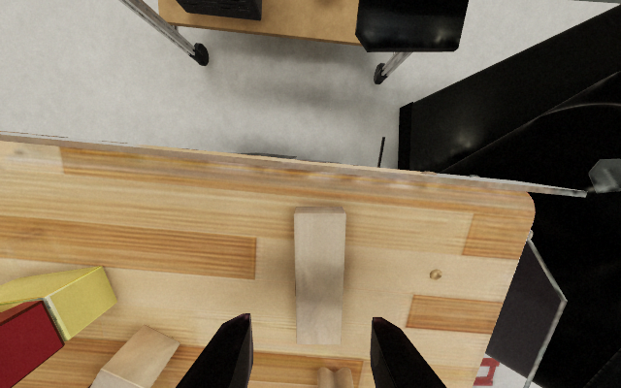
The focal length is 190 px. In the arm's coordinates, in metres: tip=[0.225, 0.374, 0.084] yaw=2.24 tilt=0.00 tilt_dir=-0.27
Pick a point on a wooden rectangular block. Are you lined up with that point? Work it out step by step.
Wooden rectangular block: pixel (324, 307)
Where the gripper would land: (311, 288)
Gap right in the image ≈ 0.008 m
Gap up in the image ≈ -0.014 m
Image right, in the arm's axes = (cos(yaw), sin(yaw)) = (cos(2.24), sin(2.24)) = (-0.620, 0.784)
Image up, in the arm's axes = (-sin(yaw), cos(yaw)) = (-0.784, -0.620)
Move = gap right × image right + gap up × image up = 0.008 × (-0.620, 0.784) + (-0.014) × (-0.784, -0.620) = (0.006, 0.015) m
Goal = tip + move = (0.225, 0.374) + (0.006, 0.015) = (0.231, 0.389) m
Distance to move = √(0.006² + 0.015²) = 0.016 m
Lined up (within 0.02 m)? 0.016 < 0.02, so yes
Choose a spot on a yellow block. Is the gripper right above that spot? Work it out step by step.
Yellow block: pixel (79, 303)
Where the gripper would land: (311, 288)
Gap right in the image ≈ -0.137 m
Gap up in the image ≈ -0.007 m
Image right, in the arm's axes = (cos(yaw), sin(yaw)) = (cos(2.24), sin(2.24)) = (-0.620, 0.784)
Image up, in the arm's axes = (-sin(yaw), cos(yaw)) = (-0.784, -0.620)
Move = gap right × image right + gap up × image up = -0.137 × (-0.620, 0.784) + (-0.007) × (-0.784, -0.620) = (0.090, -0.103) m
Goal = tip + move = (0.225, 0.374) + (0.090, -0.103) = (0.315, 0.271) m
Distance to move = √(0.090² + (-0.103)²) = 0.137 m
Lined up (within 0.02 m)? 0.137 ≥ 0.02, so no
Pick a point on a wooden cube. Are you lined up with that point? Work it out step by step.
Wooden cube: pixel (143, 351)
Where the gripper would land: (311, 288)
Gap right in the image ≈ -0.110 m
Gap up in the image ≈ -0.047 m
Image right, in the arm's axes = (cos(yaw), sin(yaw)) = (cos(2.24), sin(2.24)) = (-0.620, 0.784)
Image up, in the arm's axes = (-sin(yaw), cos(yaw)) = (-0.784, -0.620)
Move = gap right × image right + gap up × image up = -0.110 × (-0.620, 0.784) + (-0.047) × (-0.784, -0.620) = (0.105, -0.057) m
Goal = tip + move = (0.225, 0.374) + (0.105, -0.057) = (0.330, 0.317) m
Distance to move = √(0.105² + (-0.057)²) = 0.119 m
Lined up (within 0.02 m)? 0.119 ≥ 0.02, so no
